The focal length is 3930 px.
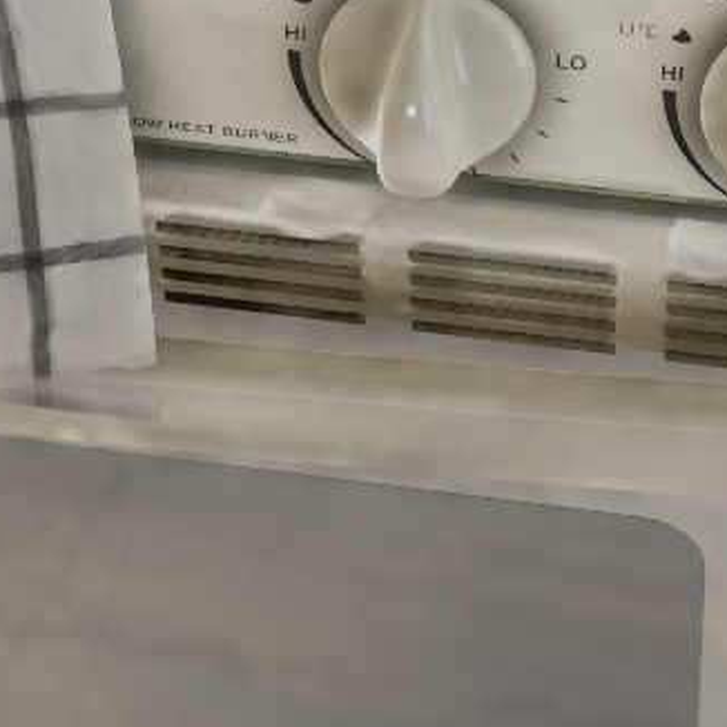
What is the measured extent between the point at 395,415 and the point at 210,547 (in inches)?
6.70

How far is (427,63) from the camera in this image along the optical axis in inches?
34.94

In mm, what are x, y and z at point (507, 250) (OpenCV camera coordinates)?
(35, -27, 953)

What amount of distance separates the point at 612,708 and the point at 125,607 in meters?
0.140

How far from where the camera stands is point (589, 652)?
1.094 m

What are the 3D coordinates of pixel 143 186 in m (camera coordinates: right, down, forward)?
(-0.054, -0.043, 0.959)

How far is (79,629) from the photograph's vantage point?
1.133 m

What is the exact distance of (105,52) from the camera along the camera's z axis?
92.2 cm

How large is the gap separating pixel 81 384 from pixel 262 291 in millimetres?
67

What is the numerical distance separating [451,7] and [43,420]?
149 millimetres

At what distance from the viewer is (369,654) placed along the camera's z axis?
111.5cm

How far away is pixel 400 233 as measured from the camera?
0.955m

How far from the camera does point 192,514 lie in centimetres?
107.8

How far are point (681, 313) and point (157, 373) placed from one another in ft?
0.424

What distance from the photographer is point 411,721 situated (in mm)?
1138

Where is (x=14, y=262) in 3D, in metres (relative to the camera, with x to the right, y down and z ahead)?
(-0.083, -0.024, 0.936)

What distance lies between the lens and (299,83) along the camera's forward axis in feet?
3.036

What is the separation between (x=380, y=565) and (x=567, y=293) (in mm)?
147
